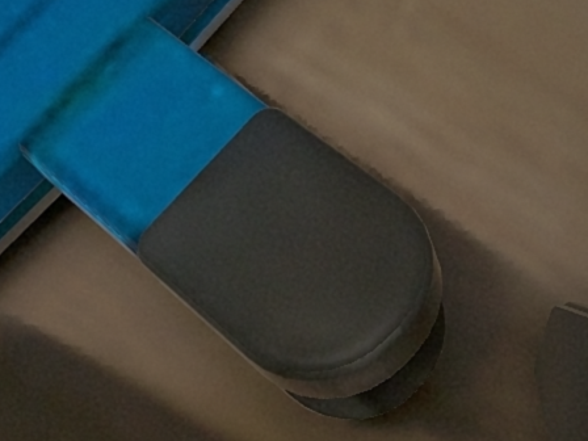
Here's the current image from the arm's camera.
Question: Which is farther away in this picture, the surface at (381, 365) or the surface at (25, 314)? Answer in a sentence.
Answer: When the surface at (381, 365) and the surface at (25, 314) are compared by camera distance, the farther is the surface at (25, 314).

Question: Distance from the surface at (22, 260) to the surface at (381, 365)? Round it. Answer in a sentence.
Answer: The distance of the surface at (381, 365) from the surface at (22, 260) is about 2 in.

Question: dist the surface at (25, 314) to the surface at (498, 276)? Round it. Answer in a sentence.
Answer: The real-world distance between the surface at (25, 314) and the surface at (498, 276) is approximately 2 in.

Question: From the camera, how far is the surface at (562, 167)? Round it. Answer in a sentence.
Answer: Along the camera's viewing axis, the surface at (562, 167) is 6 in out.

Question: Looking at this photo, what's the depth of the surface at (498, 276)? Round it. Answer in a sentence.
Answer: The surface at (498, 276) sits 6 in from the camera.

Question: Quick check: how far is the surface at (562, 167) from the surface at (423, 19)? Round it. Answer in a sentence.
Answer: Taking depth into account, the surface at (562, 167) and the surface at (423, 19) are 1 in apart.

